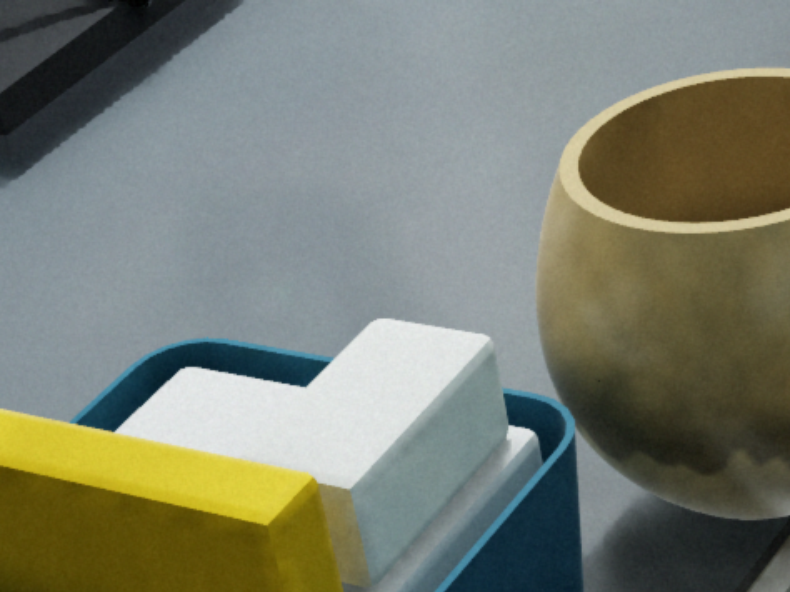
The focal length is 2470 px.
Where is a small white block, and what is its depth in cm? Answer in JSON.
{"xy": [395, 436], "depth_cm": 53.2}
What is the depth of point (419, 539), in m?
0.547
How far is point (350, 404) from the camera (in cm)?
54.4
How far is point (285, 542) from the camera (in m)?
0.501
